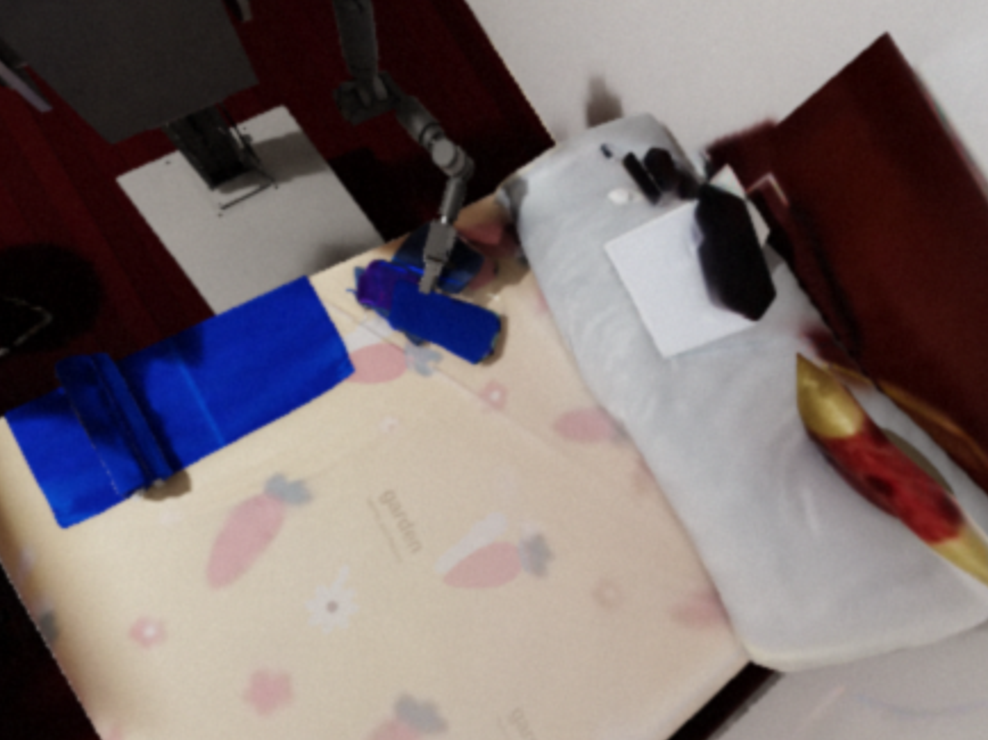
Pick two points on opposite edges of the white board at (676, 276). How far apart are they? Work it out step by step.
True size ≈ 34.3 cm
Endpoints: (648, 223), (711, 341)
Apparent size = √((711 − 648)² + (341 − 223)²) = 134 px
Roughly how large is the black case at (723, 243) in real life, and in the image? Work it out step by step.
True size ≈ 37.0 cm
Endpoints: (702, 182), (750, 320)
Apparent size = √((750 − 702)² + (320 − 182)²) = 146 px
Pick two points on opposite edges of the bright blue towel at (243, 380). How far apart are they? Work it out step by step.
True size ≈ 29.5 cm
Endpoints: (211, 318), (266, 425)
Apparent size = √((266 − 211)² + (425 − 318)²) = 120 px
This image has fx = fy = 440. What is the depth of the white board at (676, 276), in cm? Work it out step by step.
Distance from the camera = focal length × true size ÷ apparent size = 440 × 34.3 ÷ 134 = 112.6 cm
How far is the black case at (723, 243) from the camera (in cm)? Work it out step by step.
Distance from the camera = focal length × true size ÷ apparent size = 440 × 37.0 ÷ 146 = 111.5 cm
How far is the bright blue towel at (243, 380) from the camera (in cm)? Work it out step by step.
Distance from the camera = focal length × true size ÷ apparent size = 440 × 29.5 ÷ 120 = 108.2 cm
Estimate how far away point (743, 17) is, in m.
1.089
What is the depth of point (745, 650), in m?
1.164
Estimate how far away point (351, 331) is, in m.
1.139
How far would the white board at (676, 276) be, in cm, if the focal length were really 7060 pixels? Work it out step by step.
Distance from the camera = focal length × true size ÷ apparent size = 7060 × 34.3 ÷ 134 = 1807.1 cm
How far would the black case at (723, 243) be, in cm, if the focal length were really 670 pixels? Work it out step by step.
Distance from the camera = focal length × true size ÷ apparent size = 670 × 37.0 ÷ 146 = 169.8 cm
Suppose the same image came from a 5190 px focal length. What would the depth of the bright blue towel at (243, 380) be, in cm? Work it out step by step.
Distance from the camera = focal length × true size ÷ apparent size = 5190 × 29.5 ÷ 120 = 1275.9 cm
